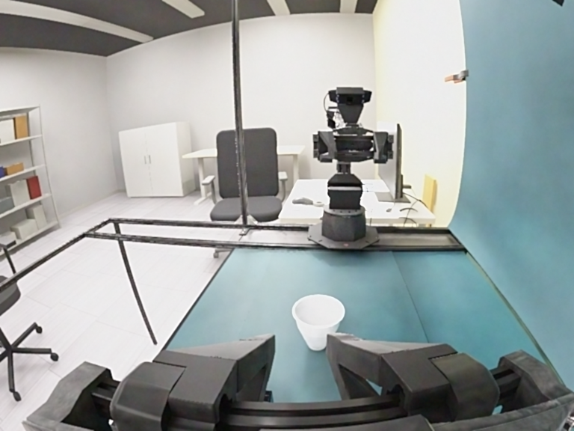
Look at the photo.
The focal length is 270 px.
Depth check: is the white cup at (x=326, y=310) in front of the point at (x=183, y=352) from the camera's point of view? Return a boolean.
False
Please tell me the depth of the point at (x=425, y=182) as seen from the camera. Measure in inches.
67.0 in.
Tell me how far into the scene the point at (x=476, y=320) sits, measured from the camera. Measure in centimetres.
43.1 cm.
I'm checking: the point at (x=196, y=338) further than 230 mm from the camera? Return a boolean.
True
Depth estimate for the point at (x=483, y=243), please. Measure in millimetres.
606 mm.
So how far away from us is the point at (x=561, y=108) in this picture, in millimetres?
289 mm.
